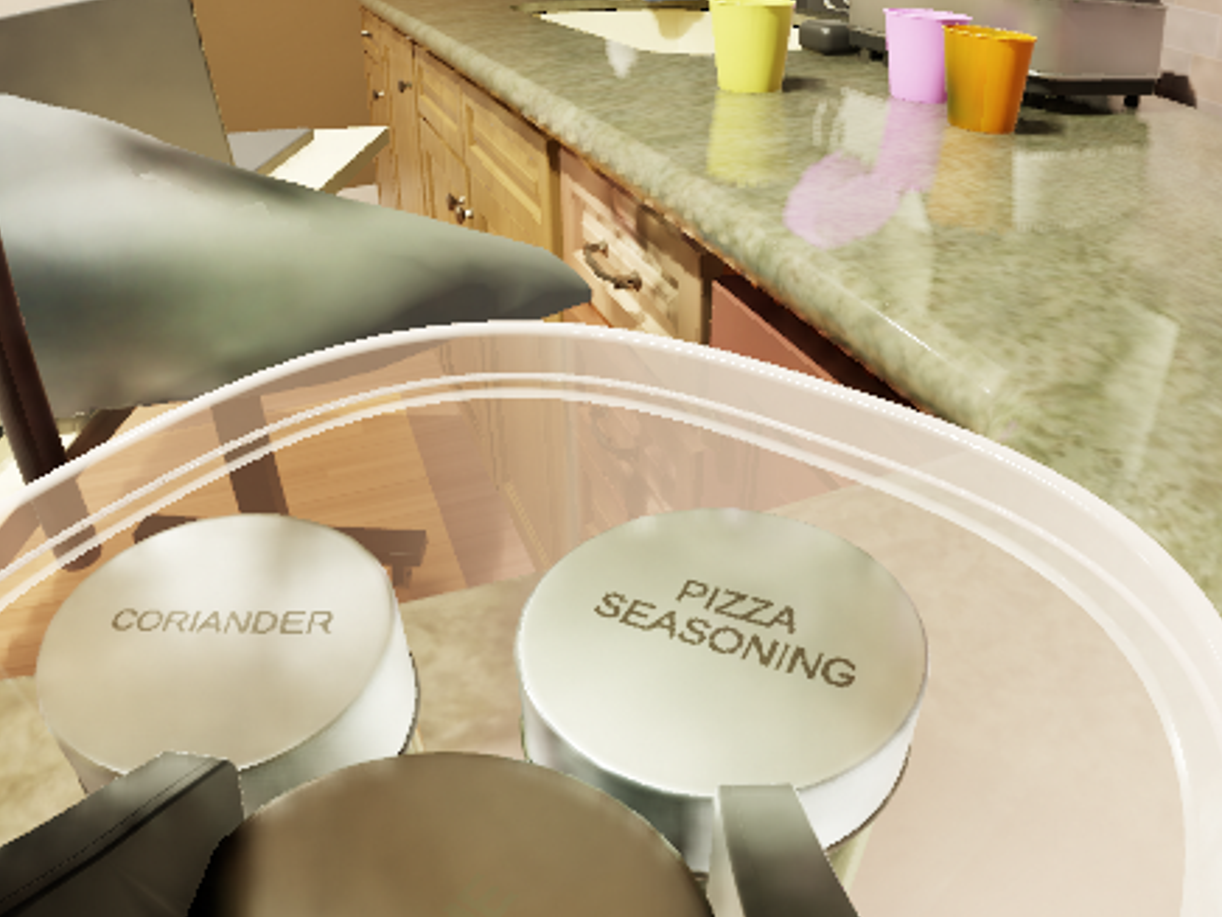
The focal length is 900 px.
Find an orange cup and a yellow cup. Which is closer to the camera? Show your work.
Orange cup: at (987, 79), depth ≈ 66.4 cm
Yellow cup: at (758, 21), depth ≈ 77.1 cm
Comparison: 66.4 < 77.1
Answer: orange cup
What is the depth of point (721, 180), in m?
0.55
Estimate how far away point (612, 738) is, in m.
0.08
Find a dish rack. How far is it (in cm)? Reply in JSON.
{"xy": [1063, 29], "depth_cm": 73.6}
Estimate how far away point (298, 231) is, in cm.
54.4
